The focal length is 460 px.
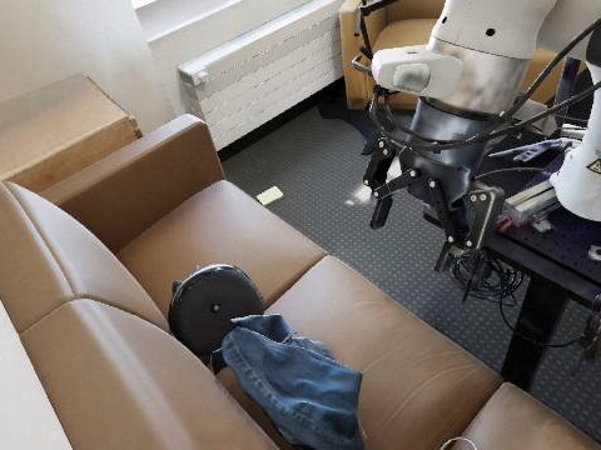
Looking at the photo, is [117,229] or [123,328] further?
[117,229]

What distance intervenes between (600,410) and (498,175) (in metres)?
0.856

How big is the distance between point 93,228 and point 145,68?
93.4 cm

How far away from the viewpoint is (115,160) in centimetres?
149.9

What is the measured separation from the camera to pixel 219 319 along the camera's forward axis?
3.881 ft

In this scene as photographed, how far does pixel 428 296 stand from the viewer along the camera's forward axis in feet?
5.845

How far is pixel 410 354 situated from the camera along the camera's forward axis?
110.2 centimetres

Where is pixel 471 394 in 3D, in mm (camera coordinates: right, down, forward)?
(384, 382, 1041)

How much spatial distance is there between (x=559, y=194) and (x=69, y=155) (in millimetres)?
1453

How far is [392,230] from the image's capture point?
6.744 ft

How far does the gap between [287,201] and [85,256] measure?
1311mm

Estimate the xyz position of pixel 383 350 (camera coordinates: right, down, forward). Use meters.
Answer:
(0.200, 0.302, 1.113)

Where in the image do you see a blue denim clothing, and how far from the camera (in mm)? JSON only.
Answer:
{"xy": [284, 364], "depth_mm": 959}

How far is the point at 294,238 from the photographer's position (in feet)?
4.817

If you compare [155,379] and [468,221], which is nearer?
[155,379]

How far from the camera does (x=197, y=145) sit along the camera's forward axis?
5.333 ft

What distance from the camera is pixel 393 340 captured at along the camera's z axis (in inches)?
44.62

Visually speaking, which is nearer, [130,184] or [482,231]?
[482,231]
